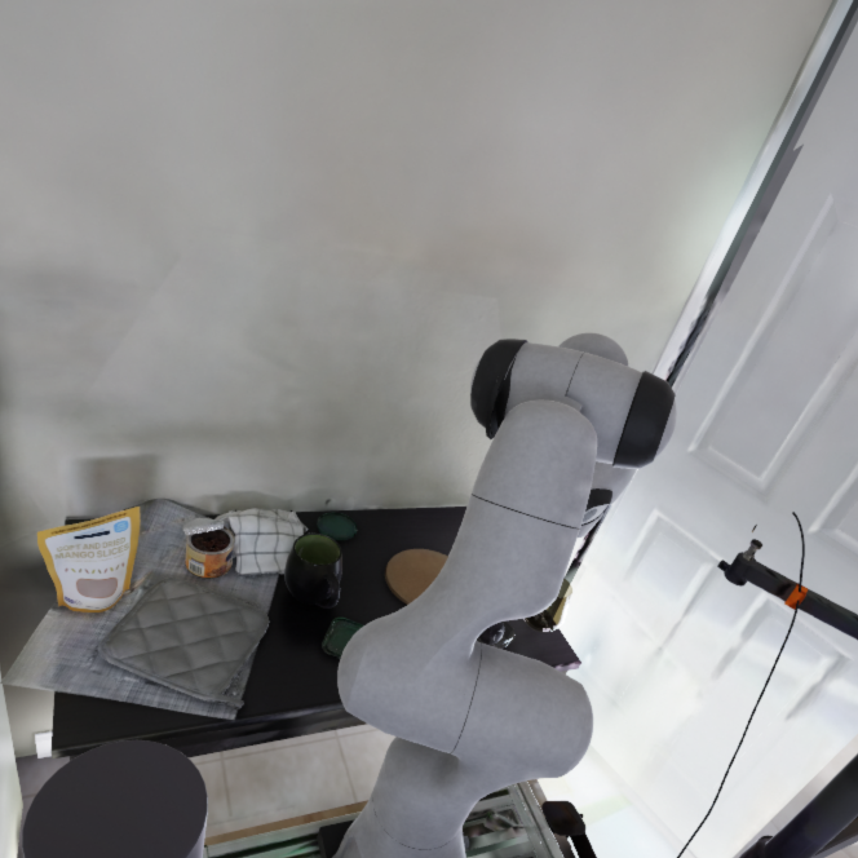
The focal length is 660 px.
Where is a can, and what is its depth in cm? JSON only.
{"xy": [216, 566], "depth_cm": 119.9}
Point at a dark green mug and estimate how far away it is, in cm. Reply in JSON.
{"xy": [323, 575], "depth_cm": 116.9}
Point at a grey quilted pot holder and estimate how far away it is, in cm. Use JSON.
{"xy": [173, 620], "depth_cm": 110.1}
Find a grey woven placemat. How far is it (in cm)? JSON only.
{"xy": [71, 662], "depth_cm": 100.2}
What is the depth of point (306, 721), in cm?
108.8
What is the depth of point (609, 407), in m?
0.649
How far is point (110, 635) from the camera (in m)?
1.050
